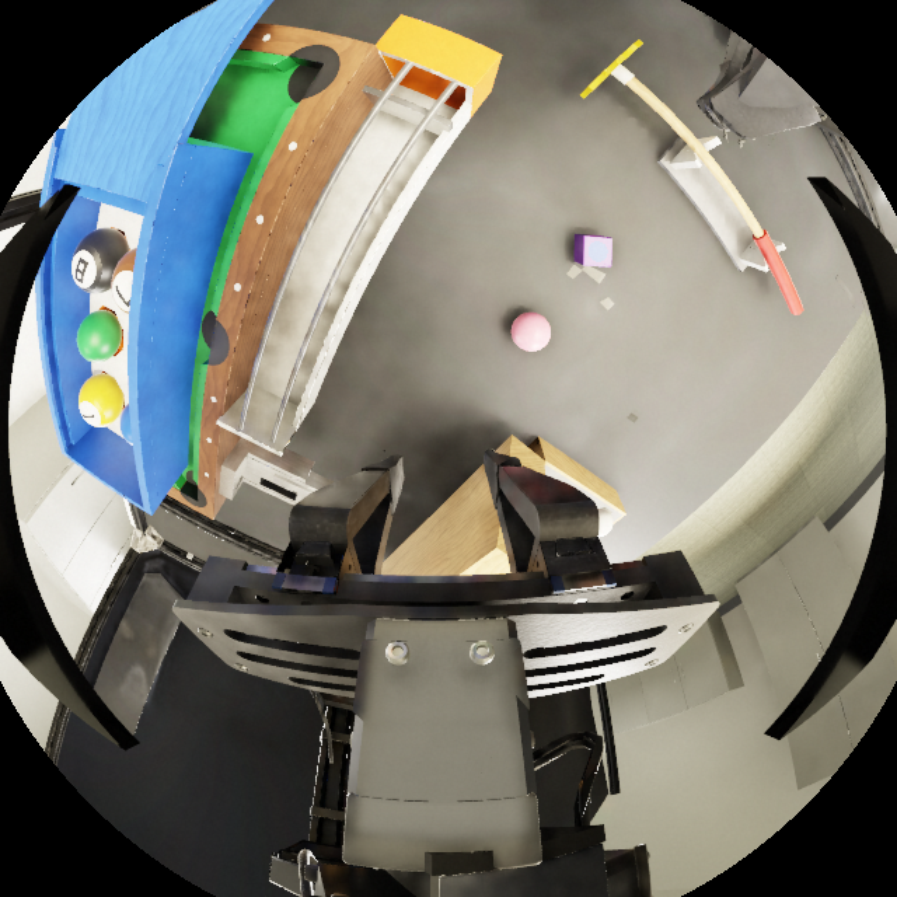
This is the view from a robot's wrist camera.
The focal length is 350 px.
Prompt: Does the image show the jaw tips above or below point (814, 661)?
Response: above

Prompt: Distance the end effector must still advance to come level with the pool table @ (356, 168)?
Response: 3.5 centimeters

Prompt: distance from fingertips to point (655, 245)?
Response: 23.4 centimeters

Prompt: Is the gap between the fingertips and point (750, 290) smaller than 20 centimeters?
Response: no

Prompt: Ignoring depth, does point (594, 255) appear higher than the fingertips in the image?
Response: yes

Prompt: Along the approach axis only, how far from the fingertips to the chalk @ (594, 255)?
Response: 9.9 centimeters

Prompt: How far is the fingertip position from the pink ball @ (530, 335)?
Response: 12.1 centimeters

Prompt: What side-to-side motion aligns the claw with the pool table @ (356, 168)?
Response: left by 4.1 centimeters

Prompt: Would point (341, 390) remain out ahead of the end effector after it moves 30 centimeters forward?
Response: no

